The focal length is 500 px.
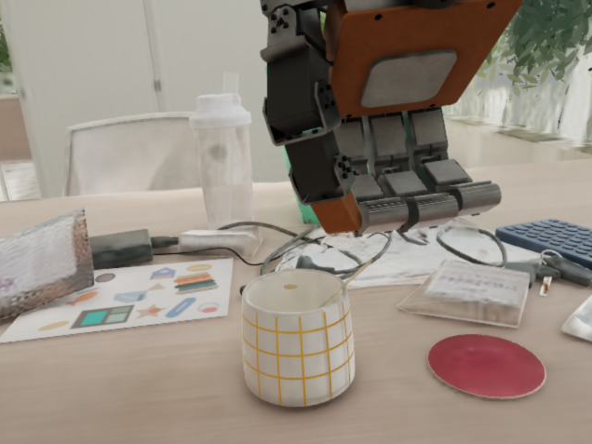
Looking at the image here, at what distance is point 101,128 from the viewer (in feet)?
3.840

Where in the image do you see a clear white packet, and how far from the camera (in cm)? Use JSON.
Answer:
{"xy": [510, 289], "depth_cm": 48.8}

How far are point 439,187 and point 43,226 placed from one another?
0.575m

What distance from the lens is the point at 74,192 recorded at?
3.815ft

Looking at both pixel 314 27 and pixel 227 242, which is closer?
pixel 314 27

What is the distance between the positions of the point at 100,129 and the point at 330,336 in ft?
3.257

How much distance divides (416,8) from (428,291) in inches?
11.58

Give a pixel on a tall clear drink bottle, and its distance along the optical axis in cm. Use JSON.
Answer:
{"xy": [225, 176], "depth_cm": 73.3}

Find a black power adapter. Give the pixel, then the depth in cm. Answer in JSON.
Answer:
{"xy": [102, 248], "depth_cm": 65.9}

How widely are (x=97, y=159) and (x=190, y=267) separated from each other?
651 millimetres

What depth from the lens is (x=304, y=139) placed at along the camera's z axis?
0.317 metres

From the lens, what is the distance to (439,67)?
1.180 feet

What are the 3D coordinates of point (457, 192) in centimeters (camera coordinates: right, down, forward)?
(11.7, -2.1, 35.8)

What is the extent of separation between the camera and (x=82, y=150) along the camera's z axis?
3.809ft

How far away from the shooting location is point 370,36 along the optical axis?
1.045ft

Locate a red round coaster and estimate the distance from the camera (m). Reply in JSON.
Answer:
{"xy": [472, 354], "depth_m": 0.417}

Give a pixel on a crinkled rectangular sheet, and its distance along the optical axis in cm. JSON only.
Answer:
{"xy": [64, 262], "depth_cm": 60.8}

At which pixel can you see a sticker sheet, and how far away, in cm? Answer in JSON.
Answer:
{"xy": [159, 297], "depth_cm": 56.0}

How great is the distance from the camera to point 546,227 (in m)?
0.671

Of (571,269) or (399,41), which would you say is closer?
(399,41)

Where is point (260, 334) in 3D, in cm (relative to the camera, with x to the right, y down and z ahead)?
(-2.6, 8.1, 35.8)

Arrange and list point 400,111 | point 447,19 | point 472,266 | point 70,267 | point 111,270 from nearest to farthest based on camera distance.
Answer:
point 447,19 → point 400,111 → point 472,266 → point 70,267 → point 111,270

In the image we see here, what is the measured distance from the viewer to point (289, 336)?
34.9 centimetres
